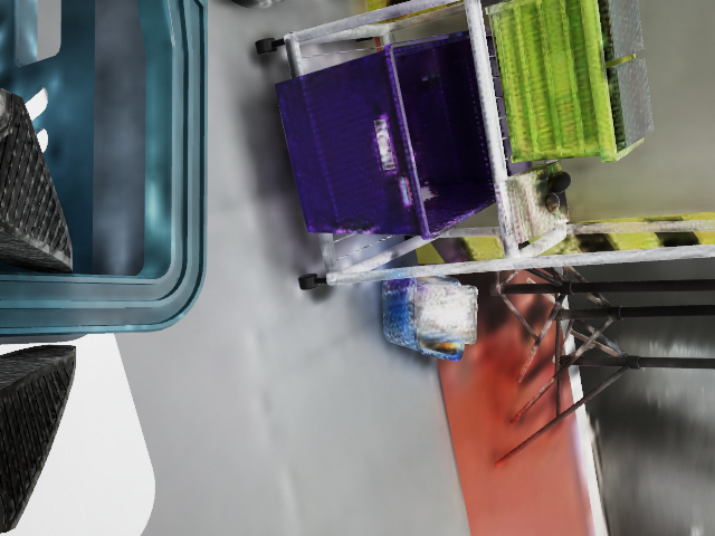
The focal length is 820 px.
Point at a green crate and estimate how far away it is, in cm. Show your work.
Pixel: (585, 51)
Opposite edges: (501, 88), (646, 70)
Span in pixels = sqrt((646 - 501)**2 + (88 - 70)**2) = 146 px
Actual span ~ 28.3 cm
Depth = focal length * actual span / span in pixels = 820 * 28.3 / 146 = 158.9 cm
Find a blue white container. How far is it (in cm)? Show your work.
Pixel: (441, 308)
Opposite edges: (383, 317), (477, 317)
Span in pixels = 477 - 383 = 94 px
Actual span ~ 23.0 cm
Depth = focal length * actual span / span in pixels = 820 * 23.0 / 94 = 200.6 cm
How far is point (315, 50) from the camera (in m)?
1.86
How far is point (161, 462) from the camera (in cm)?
147.2
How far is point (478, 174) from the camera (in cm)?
187.1
